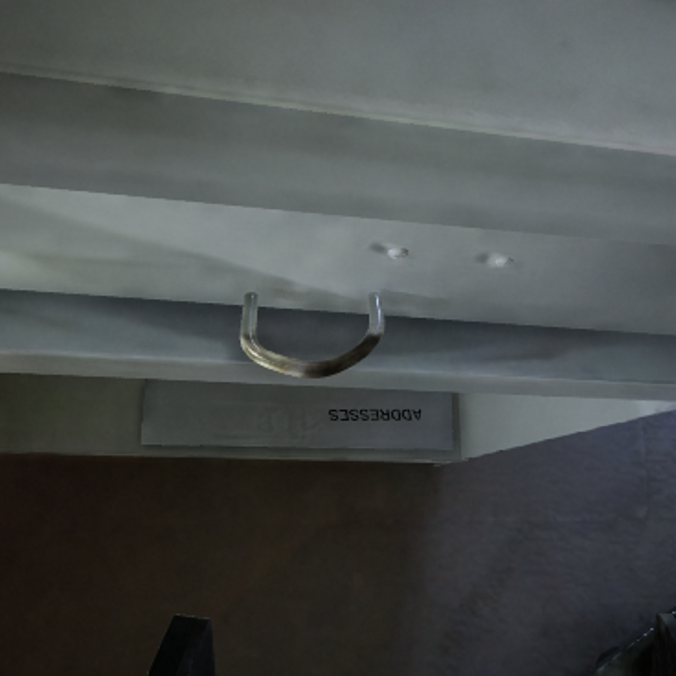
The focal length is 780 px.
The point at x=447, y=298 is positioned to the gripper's right.
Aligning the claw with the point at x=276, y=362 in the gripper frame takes 4.6cm to the left and 2.0cm up.
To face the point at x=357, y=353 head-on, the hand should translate 1.9cm to the left and 2.2cm up.
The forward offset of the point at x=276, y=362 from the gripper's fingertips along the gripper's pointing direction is 11.3cm.
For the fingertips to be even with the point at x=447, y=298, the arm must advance 14.7cm.
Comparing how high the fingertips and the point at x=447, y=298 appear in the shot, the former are lower.
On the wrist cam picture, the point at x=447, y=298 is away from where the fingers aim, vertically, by 3.5cm up.
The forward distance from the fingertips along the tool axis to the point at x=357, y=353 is 11.7cm.
